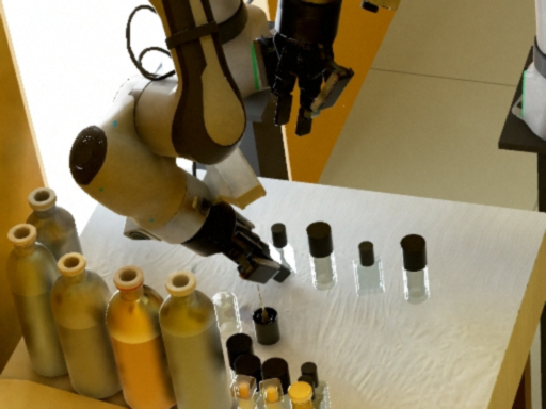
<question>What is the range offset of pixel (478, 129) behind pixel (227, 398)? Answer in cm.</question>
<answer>168</answer>
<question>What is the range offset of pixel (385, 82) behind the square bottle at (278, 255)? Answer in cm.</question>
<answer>169</answer>
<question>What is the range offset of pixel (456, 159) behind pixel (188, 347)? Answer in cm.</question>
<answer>170</answer>
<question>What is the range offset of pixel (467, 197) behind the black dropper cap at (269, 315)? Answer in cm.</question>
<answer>142</answer>
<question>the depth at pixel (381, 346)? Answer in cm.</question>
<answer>221</answer>
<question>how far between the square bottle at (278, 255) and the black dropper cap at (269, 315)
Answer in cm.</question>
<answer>9</answer>
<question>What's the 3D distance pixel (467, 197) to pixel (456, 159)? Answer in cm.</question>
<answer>13</answer>
